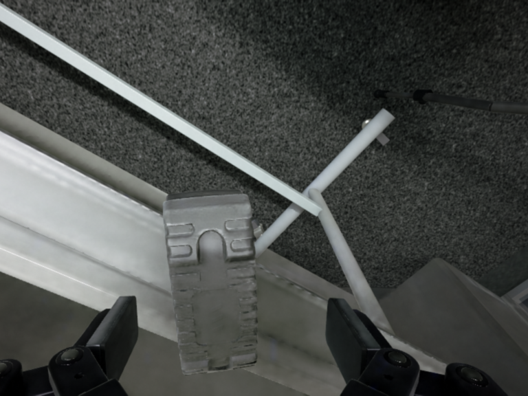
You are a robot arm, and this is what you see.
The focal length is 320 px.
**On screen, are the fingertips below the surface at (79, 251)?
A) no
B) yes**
B

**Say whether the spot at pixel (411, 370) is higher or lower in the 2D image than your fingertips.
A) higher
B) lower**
B

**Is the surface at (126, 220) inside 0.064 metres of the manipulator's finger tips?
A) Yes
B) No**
B

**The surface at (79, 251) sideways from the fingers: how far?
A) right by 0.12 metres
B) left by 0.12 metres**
B

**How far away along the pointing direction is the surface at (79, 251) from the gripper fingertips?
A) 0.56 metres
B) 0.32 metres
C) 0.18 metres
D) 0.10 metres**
D

